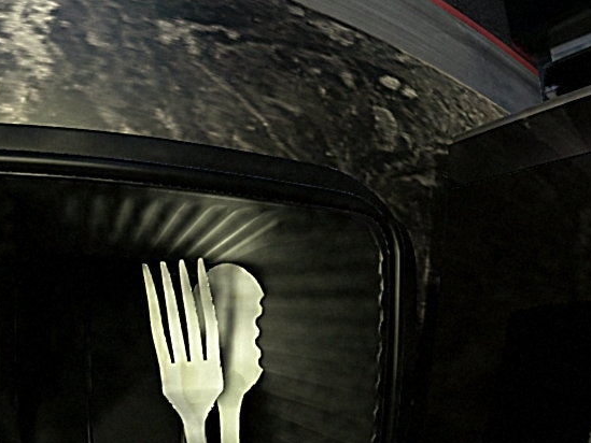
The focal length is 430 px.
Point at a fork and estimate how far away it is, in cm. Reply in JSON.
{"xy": [193, 377], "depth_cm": 16.1}
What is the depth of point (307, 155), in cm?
19.8
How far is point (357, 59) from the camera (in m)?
0.214
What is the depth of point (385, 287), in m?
0.114
